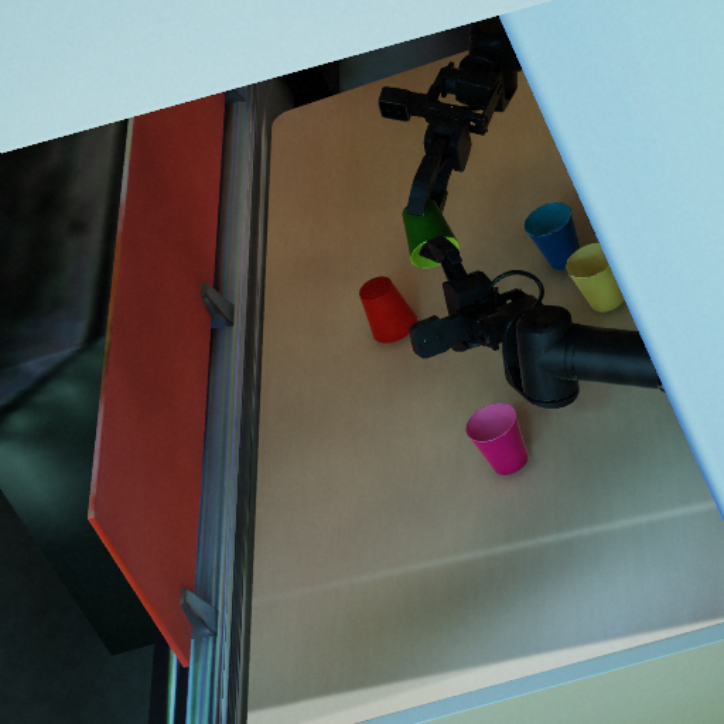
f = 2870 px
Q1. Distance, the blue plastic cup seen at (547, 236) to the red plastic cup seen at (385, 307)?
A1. 0.9 ft

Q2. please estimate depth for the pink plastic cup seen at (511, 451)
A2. 13.4 ft

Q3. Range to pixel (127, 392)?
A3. 13.3 ft

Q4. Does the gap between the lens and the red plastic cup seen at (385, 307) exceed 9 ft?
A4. yes

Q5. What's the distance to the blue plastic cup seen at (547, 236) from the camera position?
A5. 14.3 ft

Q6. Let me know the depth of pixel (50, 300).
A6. 16.3 ft

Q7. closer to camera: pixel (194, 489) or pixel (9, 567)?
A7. pixel (194, 489)

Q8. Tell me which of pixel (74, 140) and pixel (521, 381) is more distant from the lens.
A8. pixel (74, 140)

